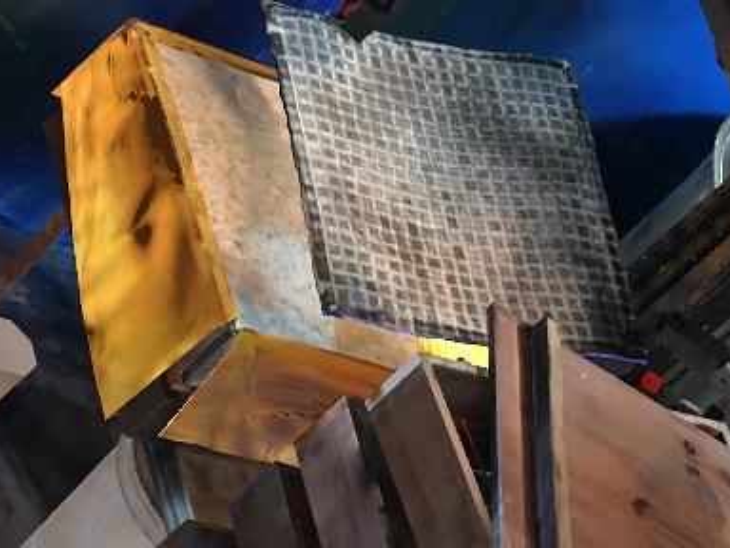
How far from the camera would you say the point at <706, 130> is? [m] Just the number.
=> 5.73
Find the distance between the point at <552, 35> and the camera. [m] Just the number.
=> 5.68
Is the camera more than 6.1 m away from the grey gridded panel at <422, 166>? Yes or no?
=> No
Find the depth of the point at <67, 134>. [m] Just the number.
=> 4.68
How far off is the point at <430, 153> from whoever took this picture? [m] Just the number.
=> 4.54
What's the spatial distance between the point at <706, 130> and the grey gridded panel at <422, 166>? [m] Just the number.
=> 1.31
distance from camera to the point at <301, 444>? [m] Just the number.
=> 4.14
